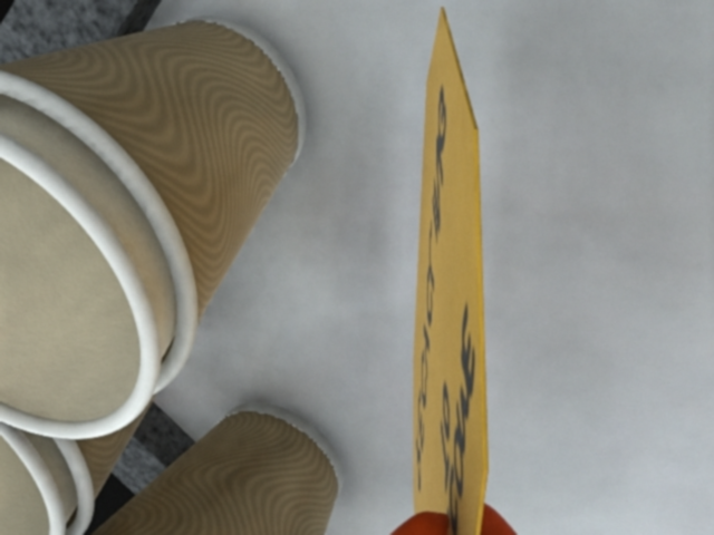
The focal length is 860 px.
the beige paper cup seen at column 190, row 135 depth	18.6 cm.
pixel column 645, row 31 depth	19.8 cm.
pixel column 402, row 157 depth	24.1 cm.
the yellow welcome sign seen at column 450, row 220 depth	13.7 cm.
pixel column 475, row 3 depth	21.0 cm.
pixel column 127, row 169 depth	16.2 cm.
